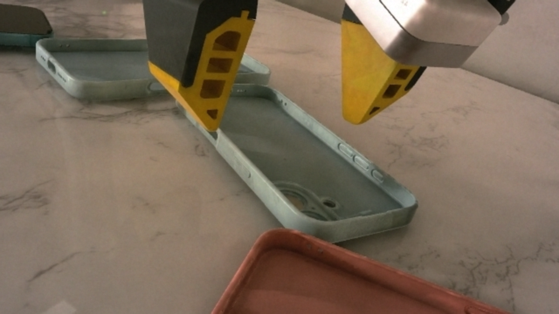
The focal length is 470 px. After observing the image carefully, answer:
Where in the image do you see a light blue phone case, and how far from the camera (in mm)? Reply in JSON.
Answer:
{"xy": [256, 138], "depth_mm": 266}

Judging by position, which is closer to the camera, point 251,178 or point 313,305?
point 313,305

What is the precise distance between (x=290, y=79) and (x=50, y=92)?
7.42 inches

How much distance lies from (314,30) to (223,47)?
415 mm

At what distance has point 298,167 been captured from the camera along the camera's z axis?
0.25 meters

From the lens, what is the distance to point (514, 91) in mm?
566

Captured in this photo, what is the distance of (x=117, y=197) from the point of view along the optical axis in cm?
19.2

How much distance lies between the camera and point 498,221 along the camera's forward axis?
0.843 ft

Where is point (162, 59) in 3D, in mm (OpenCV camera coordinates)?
(-50, -42, 201)

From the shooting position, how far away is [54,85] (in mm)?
268

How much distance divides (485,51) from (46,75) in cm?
58.2

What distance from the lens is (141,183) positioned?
0.20 meters

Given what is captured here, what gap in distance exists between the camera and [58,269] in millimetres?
152

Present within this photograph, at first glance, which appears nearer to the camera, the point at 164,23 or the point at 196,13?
the point at 196,13

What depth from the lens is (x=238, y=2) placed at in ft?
0.58

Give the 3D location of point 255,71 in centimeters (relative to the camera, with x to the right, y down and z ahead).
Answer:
(-1.9, -6.8, 36.8)

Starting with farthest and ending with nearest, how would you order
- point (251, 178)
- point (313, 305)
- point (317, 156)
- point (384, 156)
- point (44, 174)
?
point (384, 156) → point (317, 156) → point (251, 178) → point (44, 174) → point (313, 305)

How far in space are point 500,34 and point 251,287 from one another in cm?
61.2
